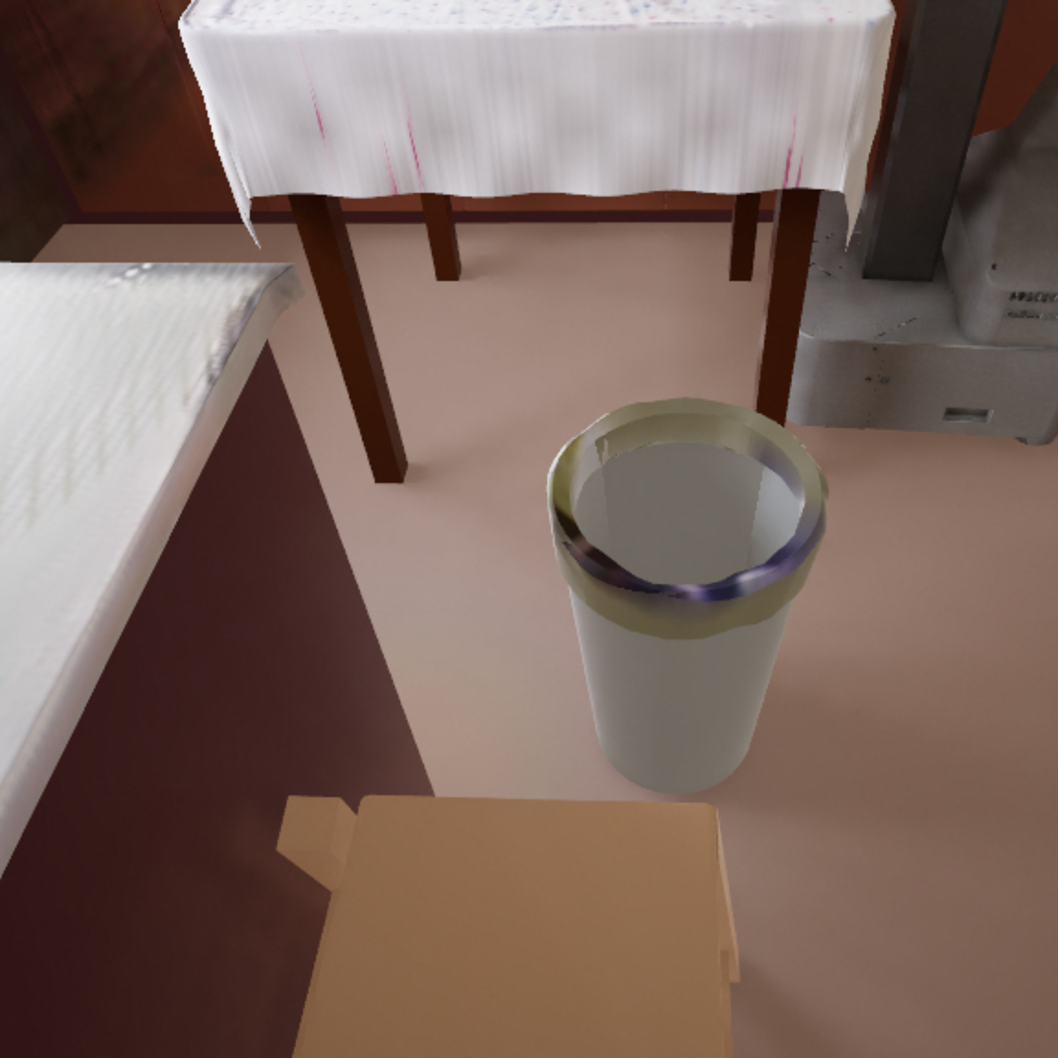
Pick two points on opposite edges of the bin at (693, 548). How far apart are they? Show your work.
True size ≈ 26.5 cm
Edge pixels: (554, 548), (784, 629)
Size in pixels = √((784 - 554)² + (629 - 548)²) = 244 px
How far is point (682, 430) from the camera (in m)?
1.040
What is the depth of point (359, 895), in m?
0.550
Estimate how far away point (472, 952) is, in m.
0.526
